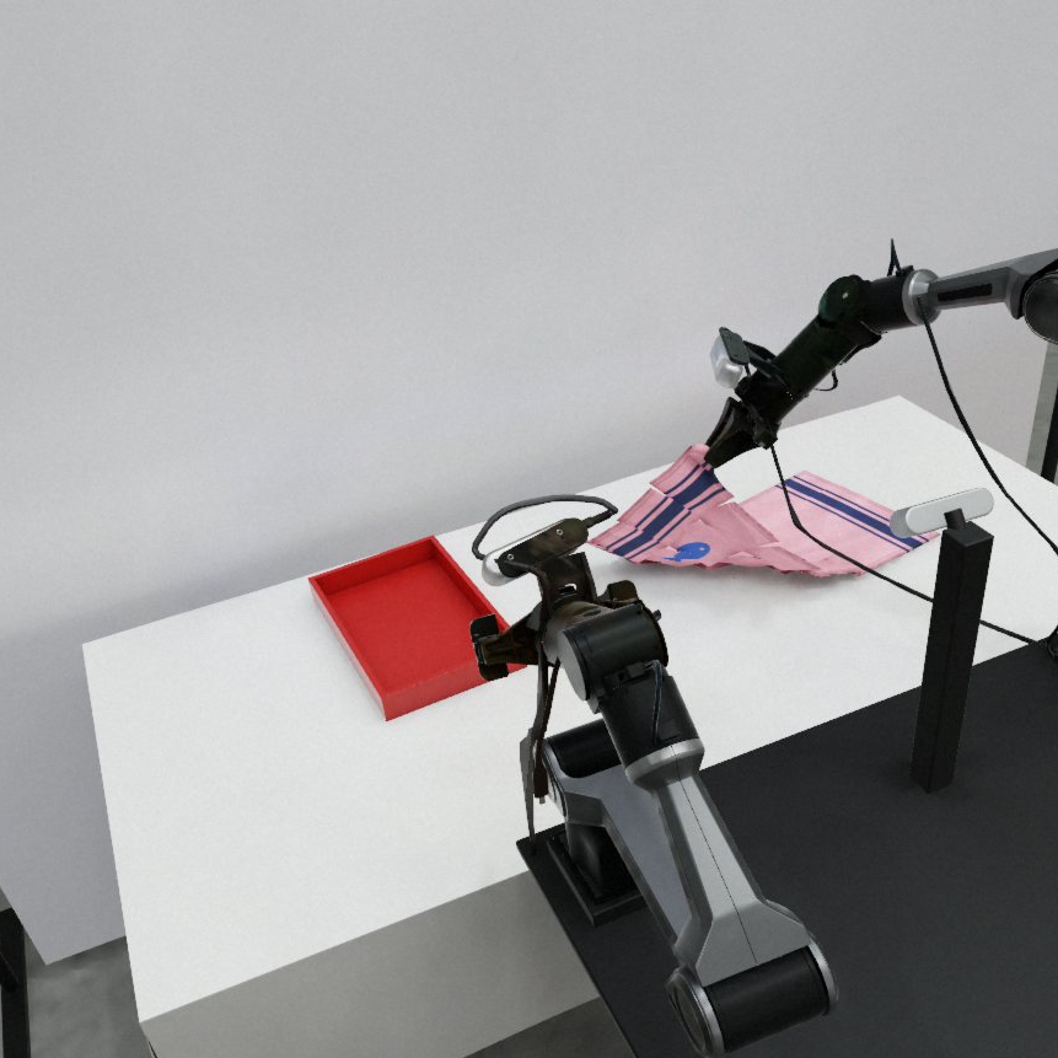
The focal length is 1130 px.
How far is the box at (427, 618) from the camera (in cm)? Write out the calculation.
True size ~ 20.2 cm
Opposite edges: (344, 651), (485, 596)
Size in the image = sqrt((485 - 344)**2 + (651 - 596)**2) = 151 px
Depth = focal length * true size / size in the image = 1130 * 20.2 / 151 = 151.2 cm
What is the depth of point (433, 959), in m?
1.203
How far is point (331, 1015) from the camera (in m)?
1.186
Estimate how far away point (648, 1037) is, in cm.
92.9
